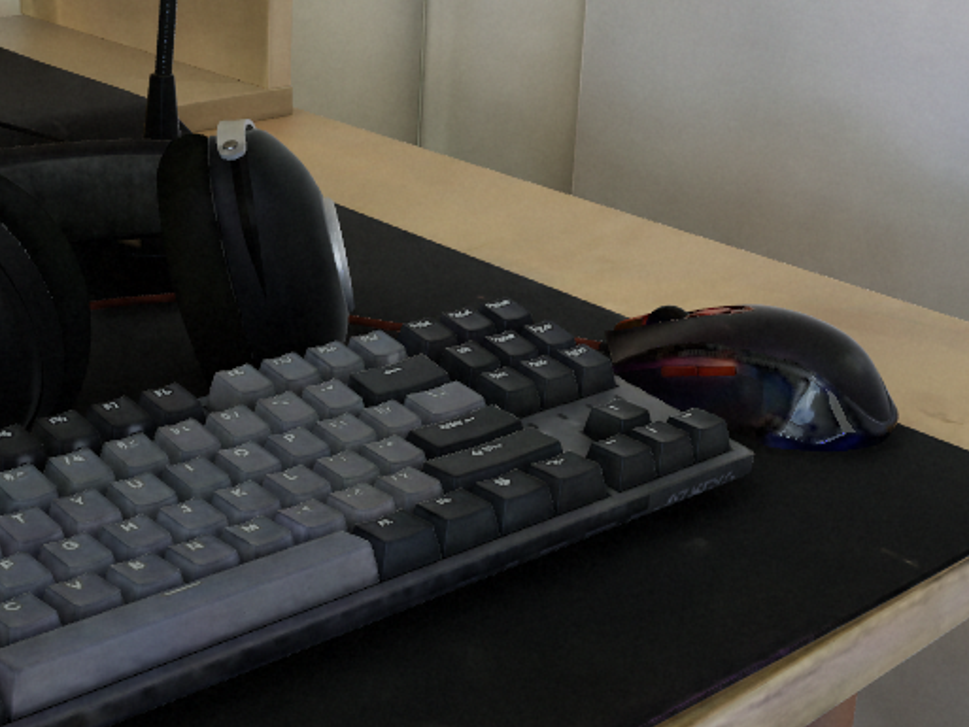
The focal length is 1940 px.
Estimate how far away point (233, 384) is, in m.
0.649
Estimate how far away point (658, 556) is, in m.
0.638
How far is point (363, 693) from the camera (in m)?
0.544
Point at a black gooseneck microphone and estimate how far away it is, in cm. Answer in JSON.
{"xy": [161, 125], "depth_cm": 85.3}
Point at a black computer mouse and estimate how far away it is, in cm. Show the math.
Location: (726, 363)
Edges: (634, 317), (895, 424)
Size in pixels = √((895 - 634)² + (424 - 317)²) = 282 px
Physical size ≈ 11.6 cm
Distance from the camera = focal length × physical size / size in pixels = 1940 × 11.6 / 282 = 79.8 cm
